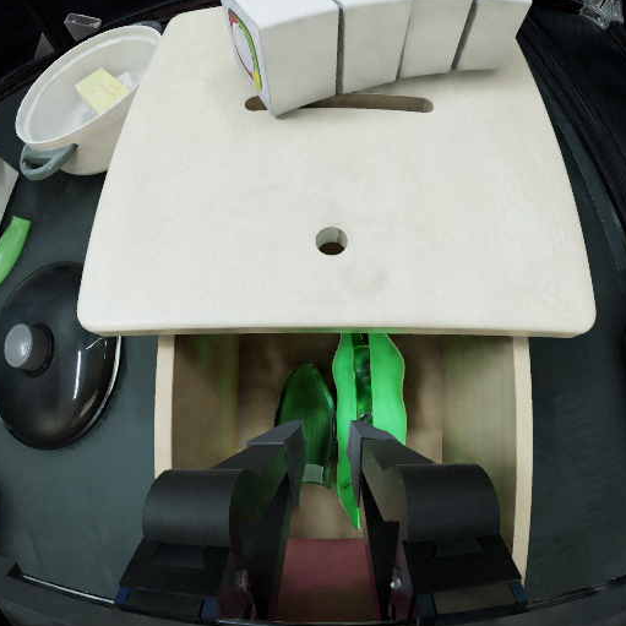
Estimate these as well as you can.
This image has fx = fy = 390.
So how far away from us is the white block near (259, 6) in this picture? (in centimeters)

7.9 cm

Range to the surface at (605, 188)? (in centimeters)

22.7 cm

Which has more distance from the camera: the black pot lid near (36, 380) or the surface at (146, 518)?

The black pot lid near (36, 380)

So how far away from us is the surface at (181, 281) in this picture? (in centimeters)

9.9 cm

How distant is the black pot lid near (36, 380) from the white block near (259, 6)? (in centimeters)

22.1 cm

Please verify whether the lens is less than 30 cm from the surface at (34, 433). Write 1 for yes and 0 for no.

1

